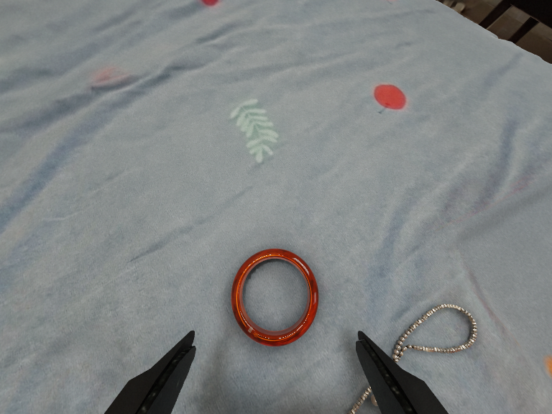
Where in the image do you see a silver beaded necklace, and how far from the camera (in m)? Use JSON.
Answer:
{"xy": [471, 338], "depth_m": 0.148}

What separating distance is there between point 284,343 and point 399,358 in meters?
0.097

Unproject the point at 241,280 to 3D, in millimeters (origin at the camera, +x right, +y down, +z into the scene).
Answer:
(-30, 65, 154)

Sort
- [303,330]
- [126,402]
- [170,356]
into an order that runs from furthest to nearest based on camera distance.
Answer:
[303,330], [170,356], [126,402]

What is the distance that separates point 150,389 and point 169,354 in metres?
0.017

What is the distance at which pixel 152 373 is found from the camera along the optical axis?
0.076 metres

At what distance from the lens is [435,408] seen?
0.064m

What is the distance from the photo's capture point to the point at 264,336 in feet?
0.451

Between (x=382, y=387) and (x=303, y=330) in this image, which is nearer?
(x=382, y=387)

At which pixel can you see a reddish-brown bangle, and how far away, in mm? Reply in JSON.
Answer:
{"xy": [264, 336], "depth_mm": 137}

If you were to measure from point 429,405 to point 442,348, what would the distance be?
4.90 inches

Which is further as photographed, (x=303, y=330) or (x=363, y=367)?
(x=303, y=330)

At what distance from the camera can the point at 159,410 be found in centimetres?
7.0

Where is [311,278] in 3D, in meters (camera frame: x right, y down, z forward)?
(0.031, 0.063, 0.154)

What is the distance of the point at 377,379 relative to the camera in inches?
3.20

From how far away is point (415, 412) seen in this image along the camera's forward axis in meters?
0.063

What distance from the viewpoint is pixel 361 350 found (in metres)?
0.097

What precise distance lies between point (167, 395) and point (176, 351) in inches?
0.62

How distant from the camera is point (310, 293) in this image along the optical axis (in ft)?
0.490
